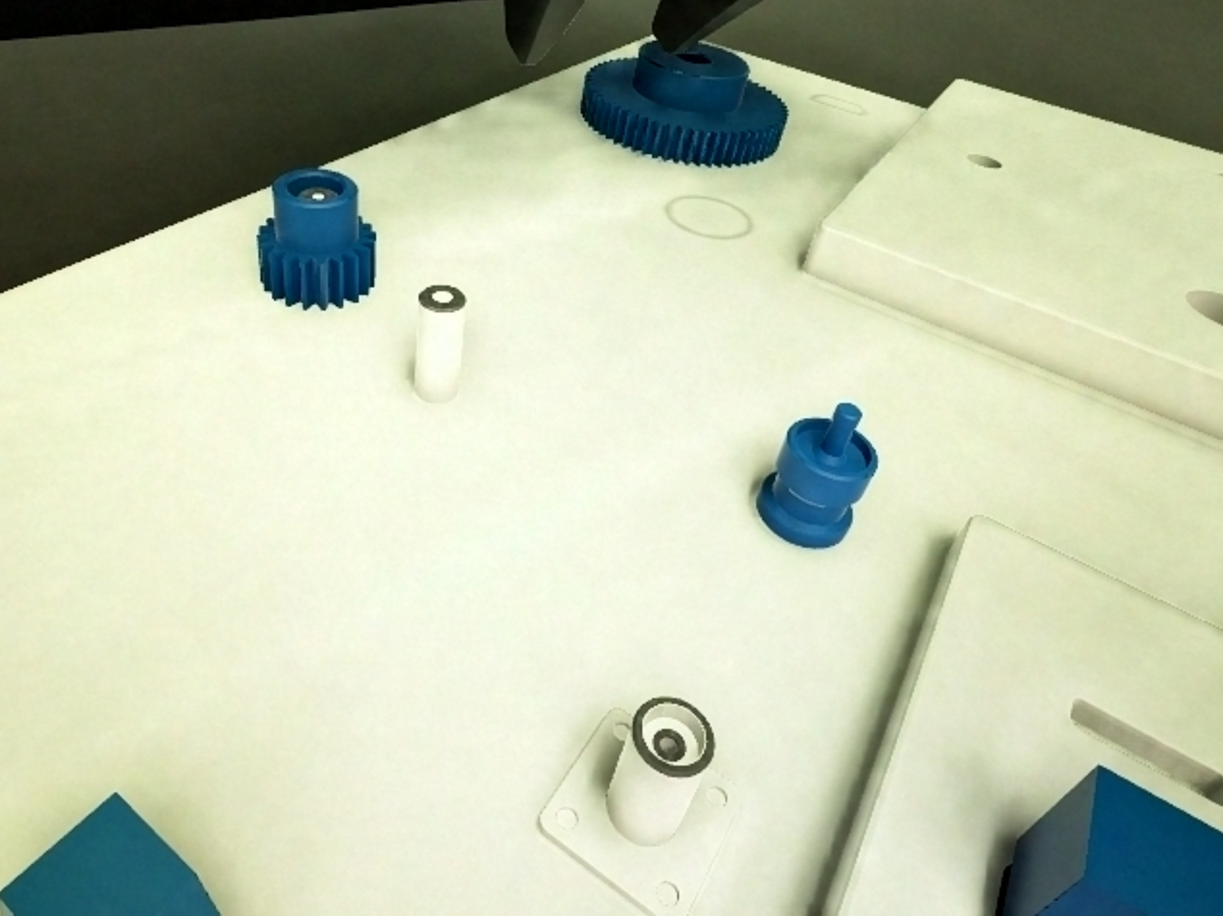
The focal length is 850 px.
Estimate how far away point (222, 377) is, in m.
0.145
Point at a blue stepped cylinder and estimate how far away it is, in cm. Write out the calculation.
Pixel: (818, 459)
Edge pixels: (787, 541), (855, 405)
Apparent size = √((855 − 787)² + (541 − 405)²) = 152 px
Physical size ≈ 2.4 cm
Depth = focal length × physical size ÷ apparent size = 850 × 2.4 ÷ 152 = 13.4 cm
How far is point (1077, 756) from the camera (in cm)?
9.7
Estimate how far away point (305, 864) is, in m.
0.087
